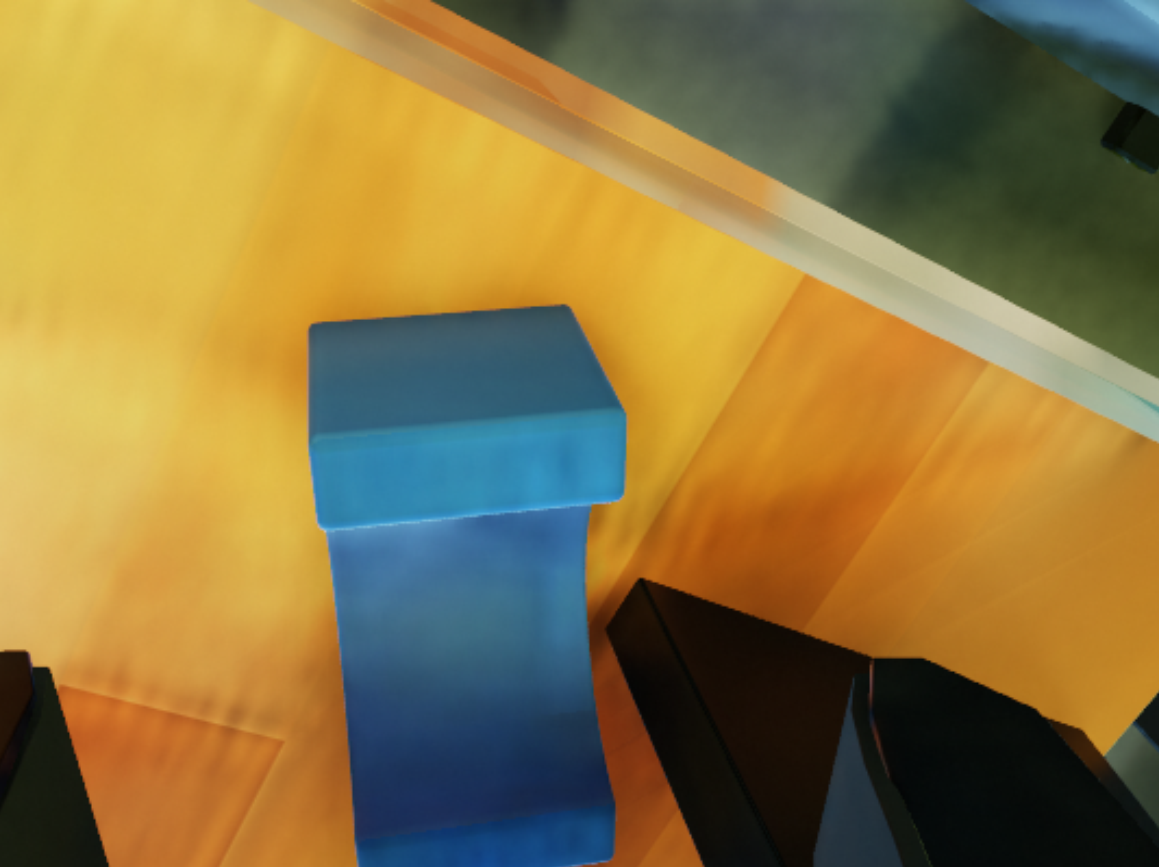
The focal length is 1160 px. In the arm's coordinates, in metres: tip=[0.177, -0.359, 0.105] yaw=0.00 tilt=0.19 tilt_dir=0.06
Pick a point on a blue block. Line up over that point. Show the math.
Blue block: pixel (462, 637)
Where the gripper would land: (416, 505)
Error right in the picture ≈ 0.005 m
Error up in the picture ≈ -0.024 m
Picture right, in the arm's axes = (cos(yaw), sin(yaw)) = (cos(0.00), sin(0.00)) = (1.000, 0.000)
Picture up, in the arm's axes = (-sin(yaw), cos(yaw)) = (0.000, 1.000)
Move = error right × picture right + error up × picture up = 0.005 × (1.000, 0.000) + (-0.024) × (0.000, 1.000) = (0.005, -0.024) m
Goal = tip + move = (0.177, -0.359) + (0.005, -0.024) = (0.182, -0.383) m
Distance to move = √(0.005² + (-0.024)²) = 0.025 m
Lined up before moving (within 0.02 m)? 0.025 ≥ 0.02, so no
